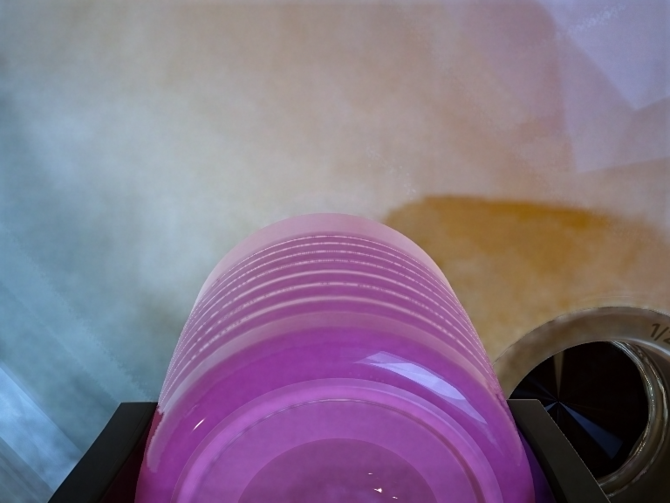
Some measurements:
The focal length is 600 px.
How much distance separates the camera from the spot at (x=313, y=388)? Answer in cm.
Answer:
around 7.7 cm
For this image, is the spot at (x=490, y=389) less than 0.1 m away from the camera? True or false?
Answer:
true
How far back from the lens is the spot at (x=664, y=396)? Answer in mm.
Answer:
around 265 mm
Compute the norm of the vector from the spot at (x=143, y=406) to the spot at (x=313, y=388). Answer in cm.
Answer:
around 4.0 cm
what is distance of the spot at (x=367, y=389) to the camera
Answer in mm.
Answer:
around 77 mm
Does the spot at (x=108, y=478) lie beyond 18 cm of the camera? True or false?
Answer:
false
